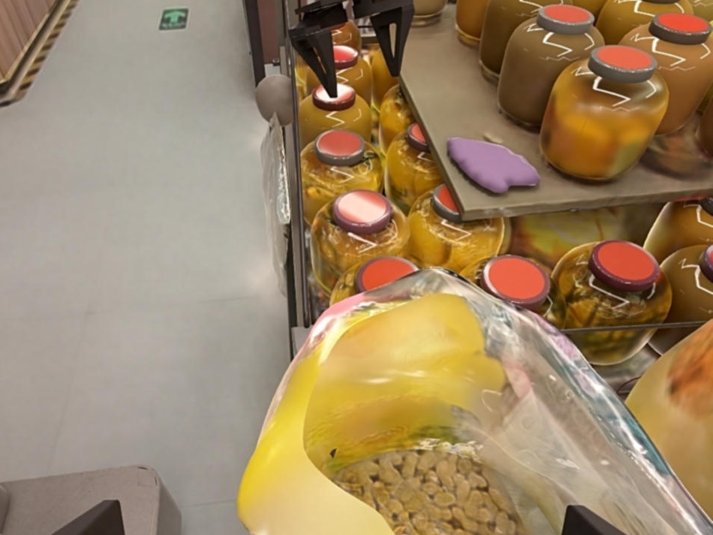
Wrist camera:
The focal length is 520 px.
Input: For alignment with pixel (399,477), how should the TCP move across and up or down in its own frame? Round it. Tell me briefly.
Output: Move the gripper 5 cm right and 26 cm down.
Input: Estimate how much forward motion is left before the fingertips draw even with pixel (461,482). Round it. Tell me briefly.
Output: Around 32 cm forward.
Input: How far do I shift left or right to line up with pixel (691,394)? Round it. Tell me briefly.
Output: Roughly 23 cm right.
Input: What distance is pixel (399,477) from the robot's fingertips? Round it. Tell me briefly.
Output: About 42 cm from pixel (399,477).
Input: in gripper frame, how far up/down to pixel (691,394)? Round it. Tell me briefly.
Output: It's 10 cm down.
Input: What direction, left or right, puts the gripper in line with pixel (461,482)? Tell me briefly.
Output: From what I can see, right.
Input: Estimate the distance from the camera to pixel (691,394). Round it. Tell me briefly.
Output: 34 cm from the camera.
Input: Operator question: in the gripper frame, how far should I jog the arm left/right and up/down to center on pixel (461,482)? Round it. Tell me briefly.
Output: It's 11 cm right and 27 cm down.
